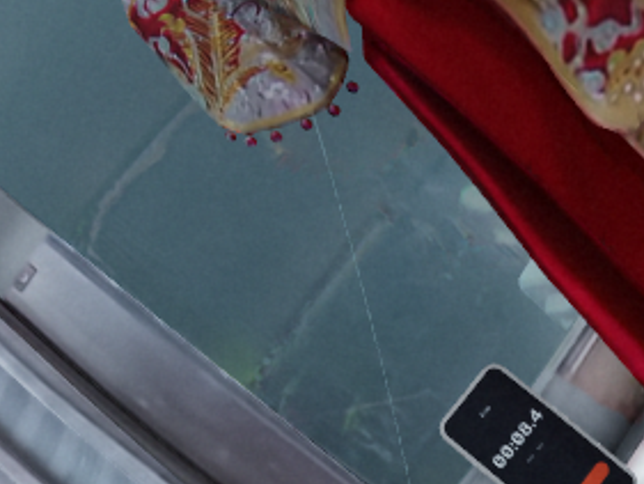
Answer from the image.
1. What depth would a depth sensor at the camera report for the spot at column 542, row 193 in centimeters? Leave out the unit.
27.6
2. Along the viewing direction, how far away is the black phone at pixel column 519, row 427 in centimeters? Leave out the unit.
44.0
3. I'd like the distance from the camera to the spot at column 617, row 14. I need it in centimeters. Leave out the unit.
17.5
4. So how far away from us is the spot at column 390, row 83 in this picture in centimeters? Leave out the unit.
31.1
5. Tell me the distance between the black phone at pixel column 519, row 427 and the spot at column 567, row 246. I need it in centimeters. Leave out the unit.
22.3
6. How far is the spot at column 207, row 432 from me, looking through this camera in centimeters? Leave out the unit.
43.3
